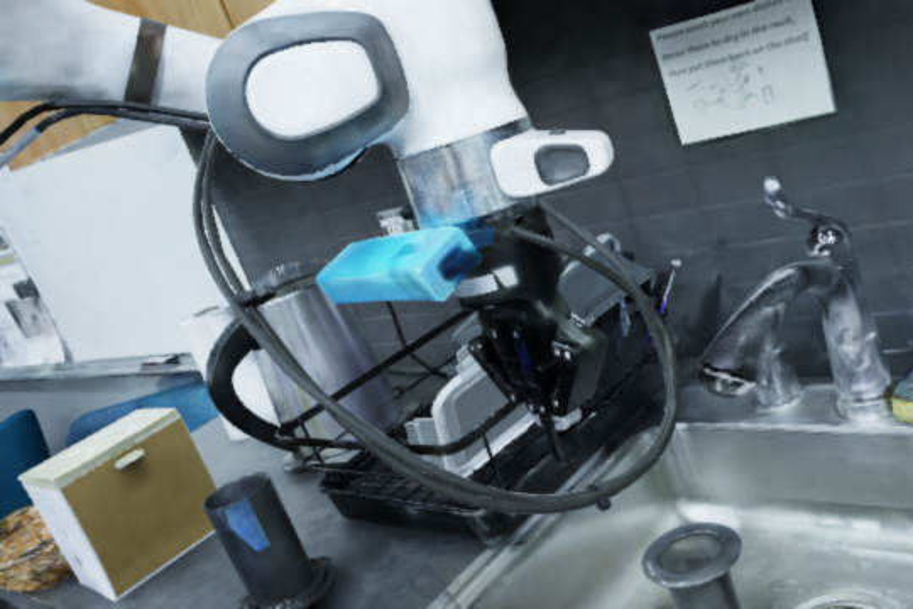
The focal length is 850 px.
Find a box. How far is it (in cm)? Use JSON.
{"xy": [41, 488], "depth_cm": 96.1}
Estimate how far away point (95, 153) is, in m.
2.07
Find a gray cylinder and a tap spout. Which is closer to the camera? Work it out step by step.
Gray cylinder: at (680, 562), depth ≈ 72.8 cm
Tap spout: at (754, 344), depth ≈ 58.4 cm
Depths: 58.4 < 72.8
Closer to the camera: tap spout
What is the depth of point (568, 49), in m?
0.99
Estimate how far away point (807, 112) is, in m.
0.86
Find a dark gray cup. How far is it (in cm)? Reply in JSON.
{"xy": [244, 538], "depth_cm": 77.8}
